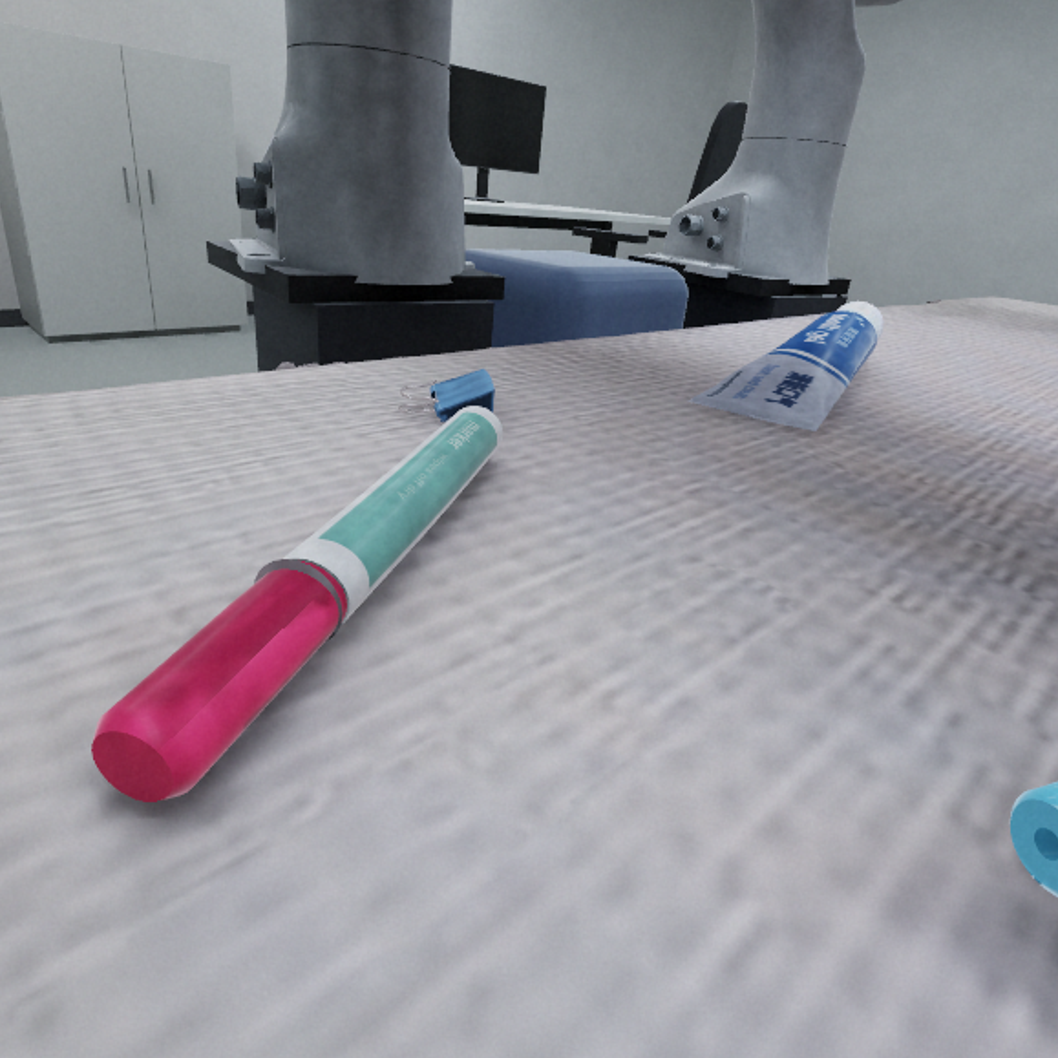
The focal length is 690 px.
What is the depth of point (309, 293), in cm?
45.7
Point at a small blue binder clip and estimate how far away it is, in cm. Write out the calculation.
Location: (476, 390)
Edge pixels: (398, 408), (495, 389)
Size in pixels = √((495 - 398)² + (408 - 389)²) = 99 px
Physical size ≈ 3.6 cm
Depth = focal length × physical size / size in pixels = 690 × 3.6 / 99 = 25.1 cm
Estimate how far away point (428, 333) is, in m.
0.509
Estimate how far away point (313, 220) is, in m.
0.467
